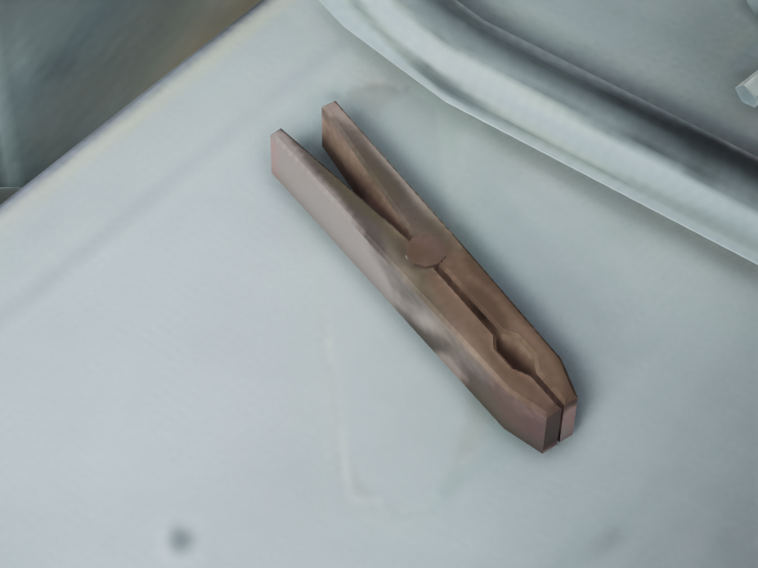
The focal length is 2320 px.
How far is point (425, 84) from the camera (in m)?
0.35
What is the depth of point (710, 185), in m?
0.33
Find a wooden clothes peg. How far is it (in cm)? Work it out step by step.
Position in the image: (438, 265)
Edges: (395, 308), (464, 246)
Span in pixels = √((464 - 395)² + (308 - 246)²) = 93 px
Actual span ≈ 1.4 cm
Distance from the camera = focal length × actual span / span in pixels = 2320 × 1.4 / 93 = 34.9 cm
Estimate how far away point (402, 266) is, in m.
0.33
